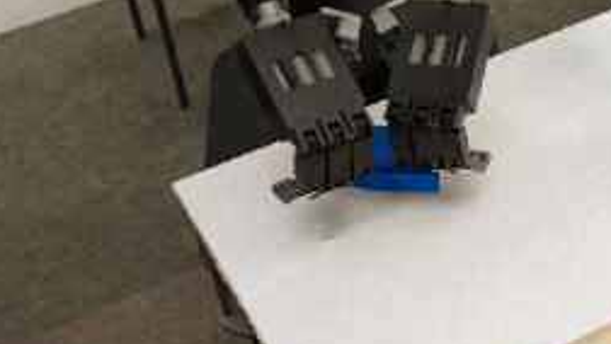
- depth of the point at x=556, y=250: 1.3m
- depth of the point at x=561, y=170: 1.4m
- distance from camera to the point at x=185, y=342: 2.1m
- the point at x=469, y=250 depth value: 1.3m
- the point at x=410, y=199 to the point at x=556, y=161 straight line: 0.2m
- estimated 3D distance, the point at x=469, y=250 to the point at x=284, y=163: 0.3m
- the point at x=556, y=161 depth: 1.4m
